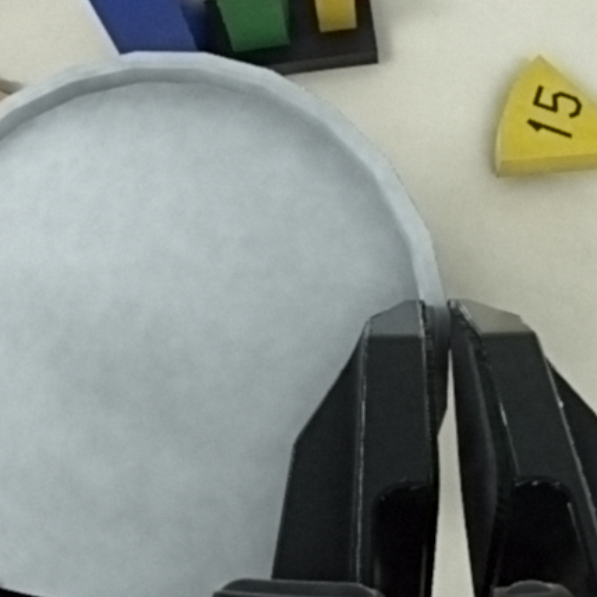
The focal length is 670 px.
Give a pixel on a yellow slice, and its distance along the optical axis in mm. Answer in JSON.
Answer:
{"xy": [557, 134], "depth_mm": 207}

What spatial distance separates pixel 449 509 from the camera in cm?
19.7

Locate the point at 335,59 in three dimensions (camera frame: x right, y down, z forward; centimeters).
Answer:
(1.3, -8.9, 23.7)

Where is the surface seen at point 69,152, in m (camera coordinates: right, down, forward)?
(-0.048, -0.029, 0.131)

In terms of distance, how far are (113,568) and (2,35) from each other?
26.1 centimetres

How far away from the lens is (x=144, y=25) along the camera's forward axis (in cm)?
21.8

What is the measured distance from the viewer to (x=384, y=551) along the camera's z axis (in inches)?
2.56

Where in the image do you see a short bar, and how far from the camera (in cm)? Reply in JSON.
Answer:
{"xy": [341, 3], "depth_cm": 22.4}

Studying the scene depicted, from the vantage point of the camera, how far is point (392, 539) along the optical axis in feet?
0.21

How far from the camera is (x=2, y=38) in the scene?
27.6cm

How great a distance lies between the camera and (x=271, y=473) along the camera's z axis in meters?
0.11

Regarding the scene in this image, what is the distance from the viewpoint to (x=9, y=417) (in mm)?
117

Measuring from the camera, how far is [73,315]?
12.1 centimetres
